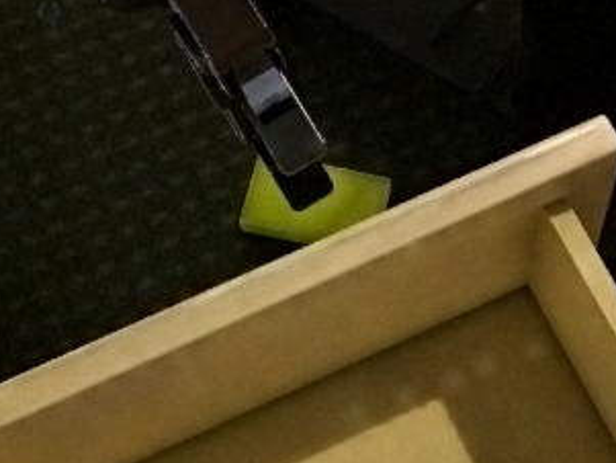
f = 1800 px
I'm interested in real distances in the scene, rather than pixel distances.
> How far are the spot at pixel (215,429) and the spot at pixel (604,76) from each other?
564 mm
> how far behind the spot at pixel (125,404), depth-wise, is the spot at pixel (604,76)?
534 mm
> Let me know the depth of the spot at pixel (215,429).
869 mm
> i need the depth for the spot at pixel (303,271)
769 mm
